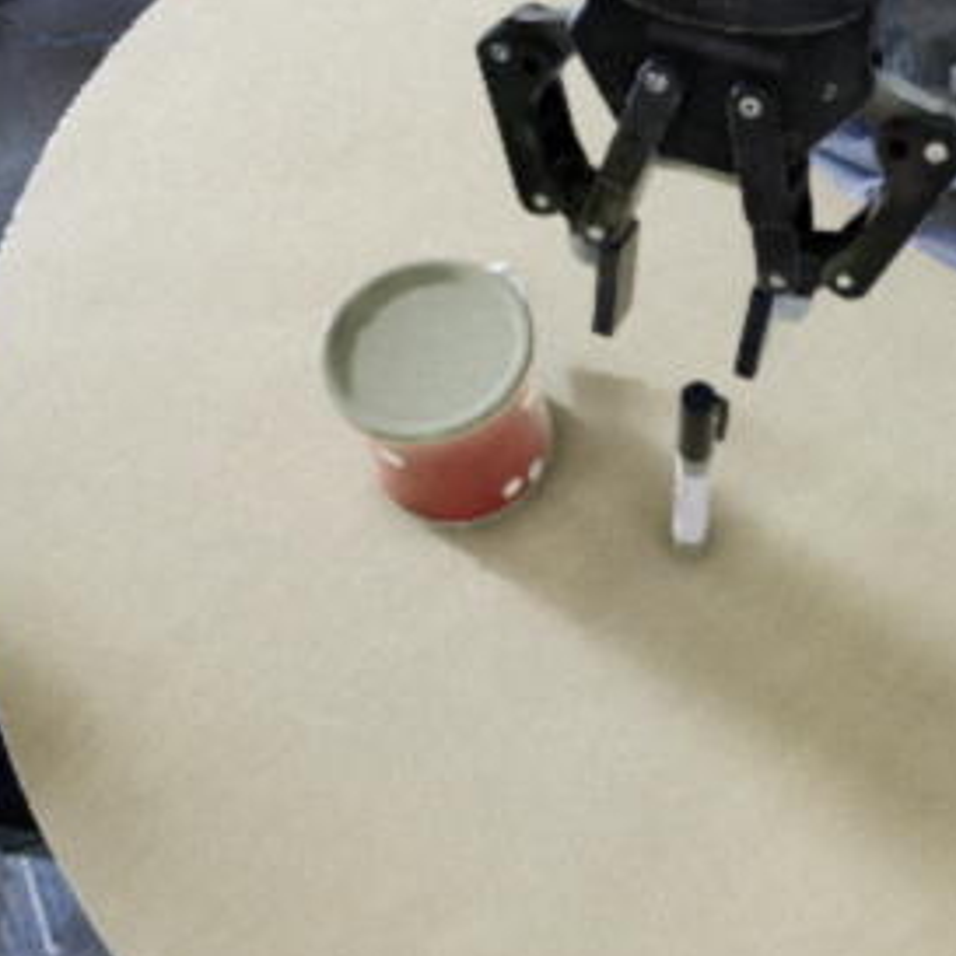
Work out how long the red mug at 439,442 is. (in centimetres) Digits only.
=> 12.8
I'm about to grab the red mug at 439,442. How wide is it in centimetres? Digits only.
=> 8.5
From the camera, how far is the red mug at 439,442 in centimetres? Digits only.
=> 40.4
